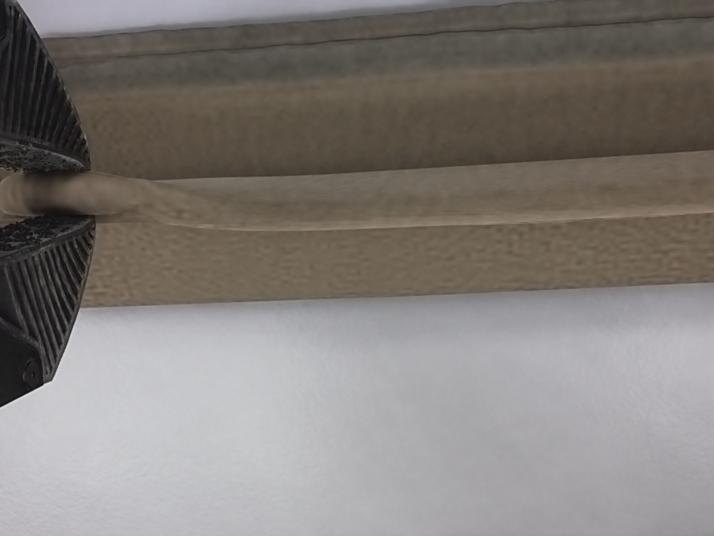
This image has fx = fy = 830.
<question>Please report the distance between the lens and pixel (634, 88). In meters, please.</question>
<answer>0.236 meters.</answer>
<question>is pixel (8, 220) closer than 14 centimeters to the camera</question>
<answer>Nope.</answer>
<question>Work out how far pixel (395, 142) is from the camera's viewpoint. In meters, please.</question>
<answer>0.246 meters.</answer>
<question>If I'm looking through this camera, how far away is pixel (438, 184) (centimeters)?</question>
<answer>21.7 centimeters.</answer>
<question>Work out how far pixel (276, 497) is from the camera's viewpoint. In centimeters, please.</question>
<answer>29.4 centimeters.</answer>
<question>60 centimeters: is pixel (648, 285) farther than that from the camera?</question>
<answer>Nope.</answer>
